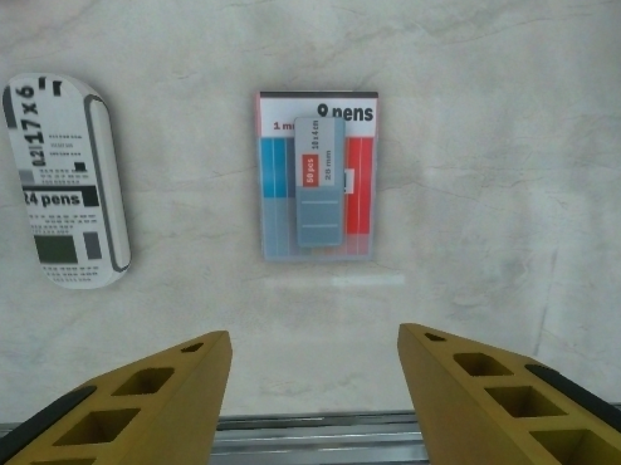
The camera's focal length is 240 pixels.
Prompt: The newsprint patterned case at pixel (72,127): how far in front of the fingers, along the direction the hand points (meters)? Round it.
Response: About 0.12 m, forward only.

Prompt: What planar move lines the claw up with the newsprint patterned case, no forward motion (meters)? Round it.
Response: I'd say 0.17 m to the left and 0.07 m up.

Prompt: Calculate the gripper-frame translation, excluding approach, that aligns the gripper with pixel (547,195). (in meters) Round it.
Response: Go 0.22 m to the right and 0.02 m up.

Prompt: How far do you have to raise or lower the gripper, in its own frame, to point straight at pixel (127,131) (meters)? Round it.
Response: You need 0.07 m up.

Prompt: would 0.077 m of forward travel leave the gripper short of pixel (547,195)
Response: Yes.

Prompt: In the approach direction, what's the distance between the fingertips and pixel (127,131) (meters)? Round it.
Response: 0.15 m more.

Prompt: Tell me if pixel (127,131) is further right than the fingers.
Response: No.

